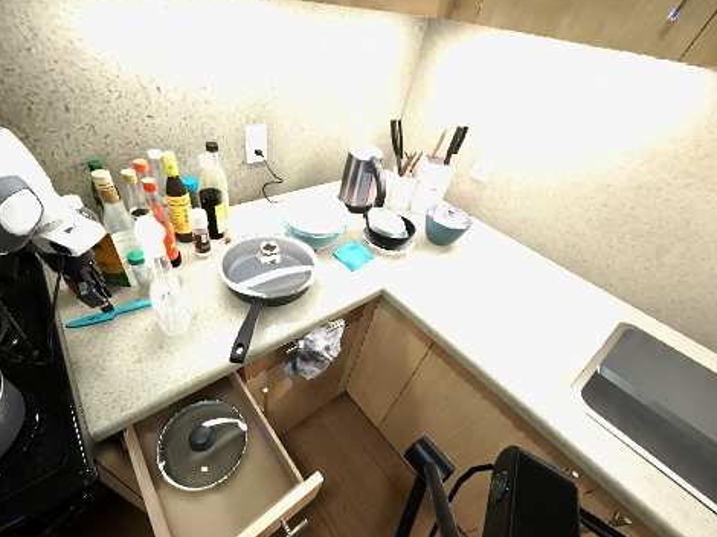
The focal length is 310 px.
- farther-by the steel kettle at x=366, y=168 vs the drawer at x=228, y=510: 60.1cm
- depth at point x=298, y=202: 104.7cm
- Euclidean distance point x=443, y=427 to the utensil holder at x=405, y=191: 87.5cm
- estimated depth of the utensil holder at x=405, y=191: 127.7cm
